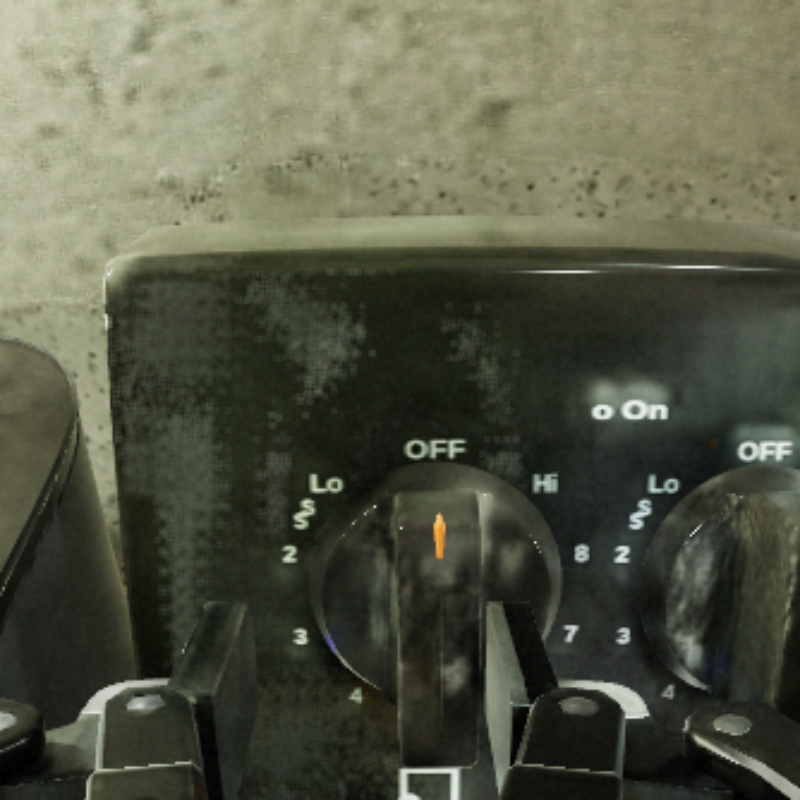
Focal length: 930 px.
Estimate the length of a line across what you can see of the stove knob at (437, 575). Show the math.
Real span ≈ 5.2 cm
Edges: (375, 687), (495, 474)
Span in the image = √((495 - 375)² + (687 - 474)²) = 244 px
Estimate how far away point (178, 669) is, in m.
0.127
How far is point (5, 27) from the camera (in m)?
0.253
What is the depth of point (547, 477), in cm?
19.6
